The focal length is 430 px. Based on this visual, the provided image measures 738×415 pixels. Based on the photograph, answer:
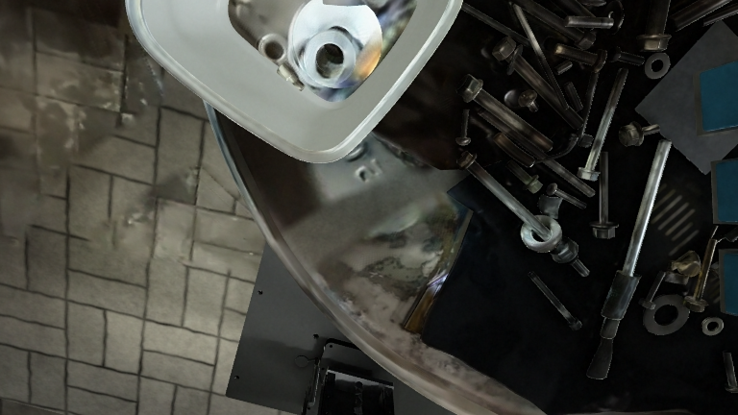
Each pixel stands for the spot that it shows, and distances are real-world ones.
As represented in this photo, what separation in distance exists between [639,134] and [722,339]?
0.159 m

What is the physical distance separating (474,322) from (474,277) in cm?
3.2

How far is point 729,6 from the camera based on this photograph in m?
0.210

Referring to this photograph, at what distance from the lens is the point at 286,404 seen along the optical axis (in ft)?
3.113

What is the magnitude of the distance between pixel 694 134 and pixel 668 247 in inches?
2.69

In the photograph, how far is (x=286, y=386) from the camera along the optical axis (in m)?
0.932

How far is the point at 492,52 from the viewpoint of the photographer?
21.3 centimetres

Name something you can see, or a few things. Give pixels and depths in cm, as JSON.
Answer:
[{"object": "small flanged bolt", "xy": [532, 183], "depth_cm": 23.0}, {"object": "shiny disc", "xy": [364, 39], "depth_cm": 20.8}, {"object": "thick flange bolt", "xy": [469, 85], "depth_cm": 21.2}, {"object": "thick dark bolt", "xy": [582, 58], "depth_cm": 21.3}]

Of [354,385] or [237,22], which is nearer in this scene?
[237,22]

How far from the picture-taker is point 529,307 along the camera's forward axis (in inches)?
10.44

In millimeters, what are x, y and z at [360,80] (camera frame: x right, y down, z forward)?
(-4, -64, 214)

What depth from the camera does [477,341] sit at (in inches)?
10.74

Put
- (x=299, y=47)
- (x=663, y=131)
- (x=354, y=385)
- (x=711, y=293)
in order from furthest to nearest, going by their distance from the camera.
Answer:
(x=354, y=385) → (x=711, y=293) → (x=663, y=131) → (x=299, y=47)

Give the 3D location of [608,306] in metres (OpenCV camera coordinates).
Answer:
(0.145, 0.060, 0.259)

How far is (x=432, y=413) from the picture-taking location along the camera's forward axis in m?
0.957

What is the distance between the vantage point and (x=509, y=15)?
212 mm

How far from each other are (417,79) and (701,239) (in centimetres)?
19.5

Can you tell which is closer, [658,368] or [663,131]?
[663,131]
